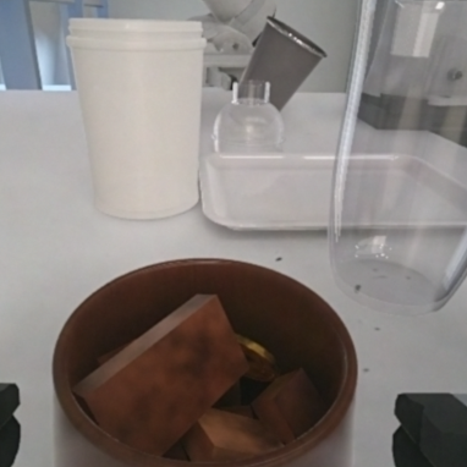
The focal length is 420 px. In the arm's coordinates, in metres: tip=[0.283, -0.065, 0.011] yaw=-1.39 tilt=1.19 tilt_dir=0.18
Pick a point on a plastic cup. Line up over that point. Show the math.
Plastic cup: pixel (122, 60)
Spot straight below the gripper: (205, 460)
Offset right in the image ≈ -0.061 m
Offset up in the image ≈ 0.228 m
Image right, in the arm's axes = (cos(yaw), sin(yaw)) = (cos(-1.39), sin(-1.39)) = (0.180, -0.984)
Image up, in the arm's axes = (-sin(yaw), cos(yaw)) = (0.984, 0.180)
Move = offset right × image right + offset up × image up = -0.061 × (0.180, -0.984) + 0.228 × (0.984, 0.180) = (0.213, 0.101) m
New position = tip + move = (0.283, -0.065) + (0.213, 0.101) = (0.496, 0.036) m
Length of the move = √(0.213² + 0.101²) = 0.236 m
Lined up before moving (within 0.02 m)? 0.236 ≥ 0.02, so no
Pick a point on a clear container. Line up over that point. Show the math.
Clear container: pixel (411, 144)
Spot straight below the gripper: (205, 460)
Offset right in the image ≈ 0.084 m
Offset up in the image ≈ 0.117 m
Image right, in the arm's axes = (cos(yaw), sin(yaw)) = (cos(-1.39), sin(-1.39)) = (0.180, -0.984)
Image up, in the arm's axes = (-sin(yaw), cos(yaw)) = (0.984, 0.180)
Move = offset right × image right + offset up × image up = 0.084 × (0.180, -0.984) + 0.117 × (0.984, 0.180) = (0.130, -0.062) m
New position = tip + move = (0.283, -0.065) + (0.130, -0.062) = (0.413, -0.127) m
Length of the move = √(0.130² + (-0.062)²) = 0.144 m
Lined up before moving (within 0.02 m)? 0.144 ≥ 0.02, so no
